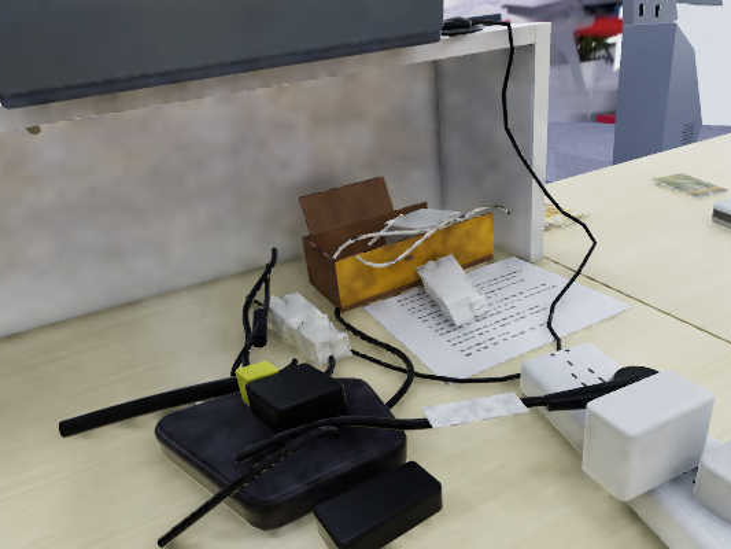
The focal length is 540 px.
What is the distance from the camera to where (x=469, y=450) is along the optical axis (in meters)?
0.356

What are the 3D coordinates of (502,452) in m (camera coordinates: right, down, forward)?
(0.089, 0.115, 0.352)

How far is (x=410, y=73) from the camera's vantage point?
2.130 ft

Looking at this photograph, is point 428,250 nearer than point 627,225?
Yes

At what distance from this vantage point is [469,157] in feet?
2.113

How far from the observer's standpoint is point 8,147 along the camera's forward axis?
51.4 cm

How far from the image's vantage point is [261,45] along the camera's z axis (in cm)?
35.5

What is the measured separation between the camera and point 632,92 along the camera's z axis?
1.934 meters

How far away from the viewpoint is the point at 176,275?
623 millimetres

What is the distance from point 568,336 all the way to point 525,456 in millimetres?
147

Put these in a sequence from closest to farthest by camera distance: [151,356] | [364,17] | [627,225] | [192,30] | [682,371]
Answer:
[192,30]
[364,17]
[682,371]
[151,356]
[627,225]

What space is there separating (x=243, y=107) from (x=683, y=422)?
501 millimetres

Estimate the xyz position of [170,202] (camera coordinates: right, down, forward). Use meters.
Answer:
(-0.214, -0.079, 0.592)

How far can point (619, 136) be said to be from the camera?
2037 mm

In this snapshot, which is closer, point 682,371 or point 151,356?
point 682,371

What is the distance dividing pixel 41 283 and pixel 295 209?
0.935 ft

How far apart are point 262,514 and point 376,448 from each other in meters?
0.076
